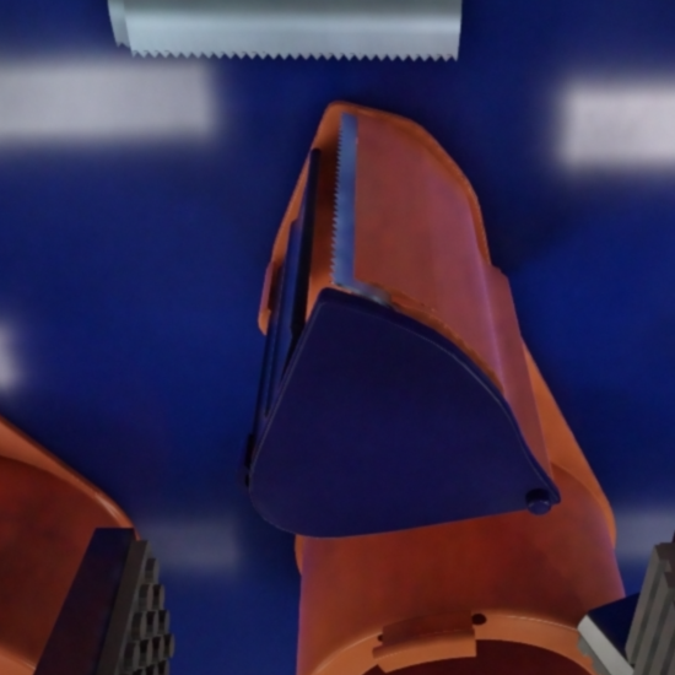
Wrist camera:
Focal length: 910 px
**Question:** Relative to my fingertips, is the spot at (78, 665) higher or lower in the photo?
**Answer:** lower

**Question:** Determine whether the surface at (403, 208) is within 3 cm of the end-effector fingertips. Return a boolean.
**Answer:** false

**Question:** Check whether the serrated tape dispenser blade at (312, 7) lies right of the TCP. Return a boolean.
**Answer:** false

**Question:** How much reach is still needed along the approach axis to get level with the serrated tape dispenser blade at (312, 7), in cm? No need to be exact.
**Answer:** 7

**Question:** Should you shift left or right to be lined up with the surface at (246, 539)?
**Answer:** left

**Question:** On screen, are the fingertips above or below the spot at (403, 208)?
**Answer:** below

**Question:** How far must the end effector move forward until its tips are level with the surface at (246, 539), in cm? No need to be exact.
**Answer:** 7

